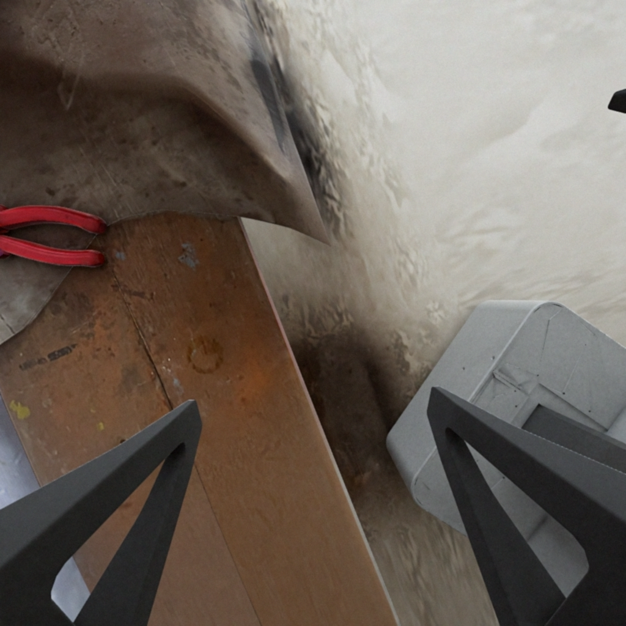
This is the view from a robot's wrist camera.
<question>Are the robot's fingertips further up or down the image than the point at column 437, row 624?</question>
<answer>The robot's fingertips are further up in the image.</answer>
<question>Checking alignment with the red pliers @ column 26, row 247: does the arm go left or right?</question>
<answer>Should be left.</answer>
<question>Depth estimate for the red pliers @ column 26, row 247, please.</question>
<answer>Maybe 30.0 centimetres.</answer>
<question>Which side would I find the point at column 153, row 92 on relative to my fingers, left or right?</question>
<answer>I'd say left.</answer>
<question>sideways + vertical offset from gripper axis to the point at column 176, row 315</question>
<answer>Go 15.4 centimetres to the left and 6.4 centimetres down.</answer>
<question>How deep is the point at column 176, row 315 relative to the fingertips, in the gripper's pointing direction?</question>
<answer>Estimated 21.2 centimetres.</answer>
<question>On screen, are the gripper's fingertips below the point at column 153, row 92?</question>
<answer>Yes.</answer>
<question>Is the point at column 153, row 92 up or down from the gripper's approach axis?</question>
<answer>You'd move up.</answer>
